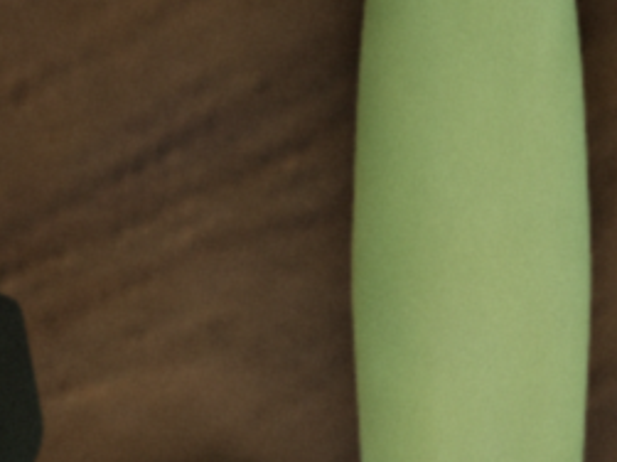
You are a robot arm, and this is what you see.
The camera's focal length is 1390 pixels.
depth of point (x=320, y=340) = 13.8cm.
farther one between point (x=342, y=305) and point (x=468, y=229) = Point (x=342, y=305).
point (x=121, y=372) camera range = 14.2cm.
